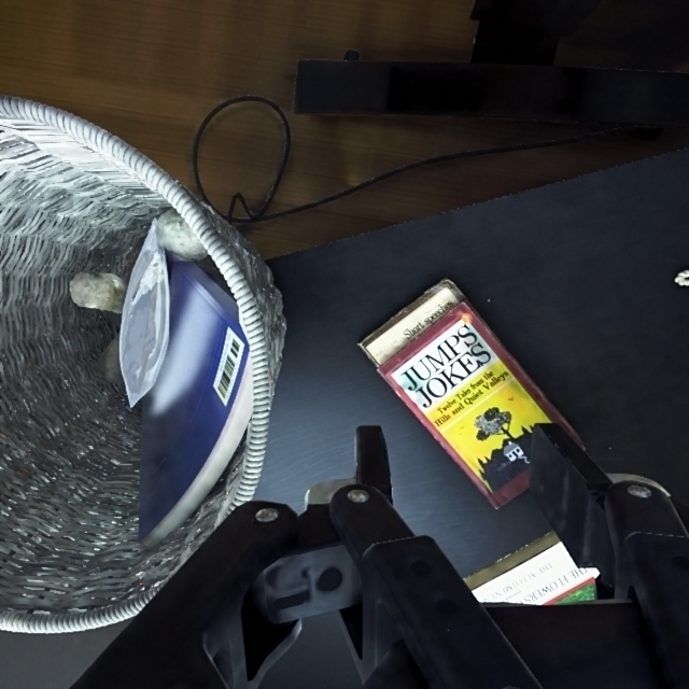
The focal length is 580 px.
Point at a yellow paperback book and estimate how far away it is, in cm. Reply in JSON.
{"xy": [463, 405], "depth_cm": 53.5}
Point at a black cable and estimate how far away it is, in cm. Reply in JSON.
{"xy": [259, 99], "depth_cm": 95.8}
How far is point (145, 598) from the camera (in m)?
0.307
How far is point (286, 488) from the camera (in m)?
0.596
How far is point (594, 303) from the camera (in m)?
0.537
